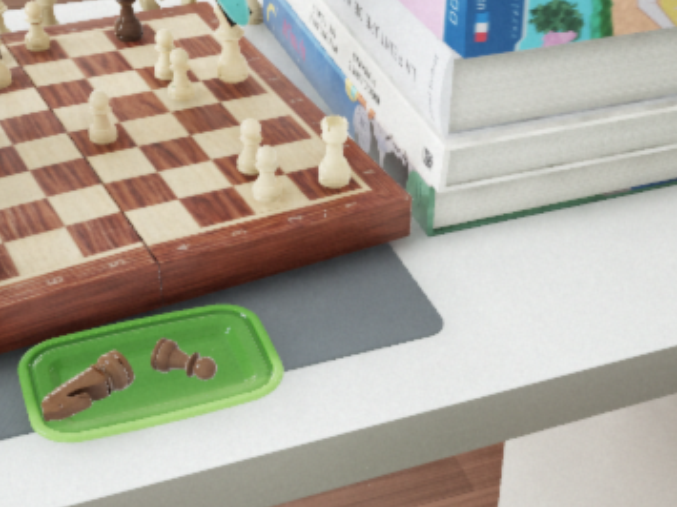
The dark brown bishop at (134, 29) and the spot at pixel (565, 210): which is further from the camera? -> The dark brown bishop at (134, 29).
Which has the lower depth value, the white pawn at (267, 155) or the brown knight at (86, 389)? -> The brown knight.
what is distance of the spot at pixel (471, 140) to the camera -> 64.8 cm.
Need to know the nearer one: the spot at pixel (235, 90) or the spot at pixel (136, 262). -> The spot at pixel (136, 262).
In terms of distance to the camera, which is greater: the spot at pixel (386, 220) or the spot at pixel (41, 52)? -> The spot at pixel (41, 52).
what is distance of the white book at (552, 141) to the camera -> 66.8 cm.
